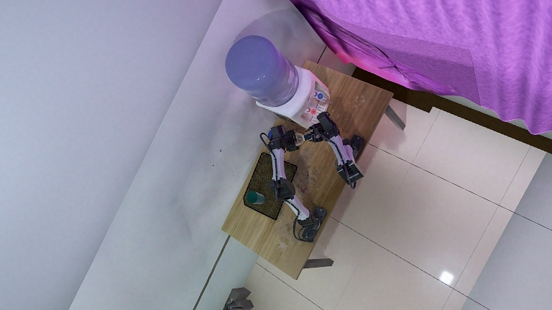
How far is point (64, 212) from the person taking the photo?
6.345 ft

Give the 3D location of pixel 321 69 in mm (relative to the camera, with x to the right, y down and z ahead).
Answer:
(279, -526, 2849)

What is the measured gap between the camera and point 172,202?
2467mm

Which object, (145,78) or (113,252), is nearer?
(145,78)

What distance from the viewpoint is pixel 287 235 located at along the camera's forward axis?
9.023ft

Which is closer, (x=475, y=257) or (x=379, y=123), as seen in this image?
(x=475, y=257)

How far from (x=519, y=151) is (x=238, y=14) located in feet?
6.405

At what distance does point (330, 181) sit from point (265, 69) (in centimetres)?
87.9

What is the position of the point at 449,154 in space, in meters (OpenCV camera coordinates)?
(1.159, -0.002, 3.109)

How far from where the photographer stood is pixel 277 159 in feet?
7.865

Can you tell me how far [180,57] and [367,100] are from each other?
113.7 centimetres

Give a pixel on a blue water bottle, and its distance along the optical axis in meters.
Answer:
[251,70], 2.121 meters

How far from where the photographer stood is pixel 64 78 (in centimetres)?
167.5

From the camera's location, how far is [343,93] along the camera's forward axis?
2.755 meters

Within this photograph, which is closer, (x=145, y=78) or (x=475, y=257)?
(x=145, y=78)

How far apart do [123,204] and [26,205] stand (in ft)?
1.550

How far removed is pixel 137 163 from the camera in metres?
2.146

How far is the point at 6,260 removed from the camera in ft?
5.937
